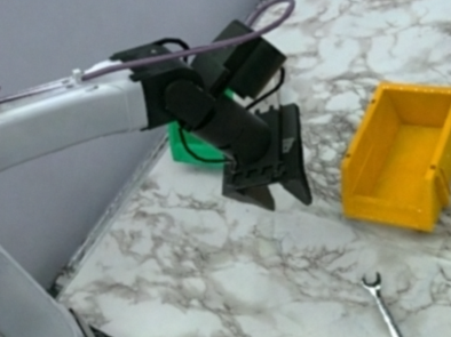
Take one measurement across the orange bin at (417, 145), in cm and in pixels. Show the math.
True span ≈ 18.5 cm
Opposite edges: (393, 225), (418, 85)
Apparent span = √((418 - 393)² + (225 - 85)²) = 142 px
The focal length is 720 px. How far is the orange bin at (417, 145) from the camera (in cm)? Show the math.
Depth = focal length · true span / apparent span = 720 · 18.5 / 142 = 93.8 cm
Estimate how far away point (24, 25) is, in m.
1.043
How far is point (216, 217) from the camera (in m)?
1.049
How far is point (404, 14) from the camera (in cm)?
115.1
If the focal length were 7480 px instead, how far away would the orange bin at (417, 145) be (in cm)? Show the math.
Depth = focal length · true span / apparent span = 7480 · 18.5 / 142 = 974.5 cm
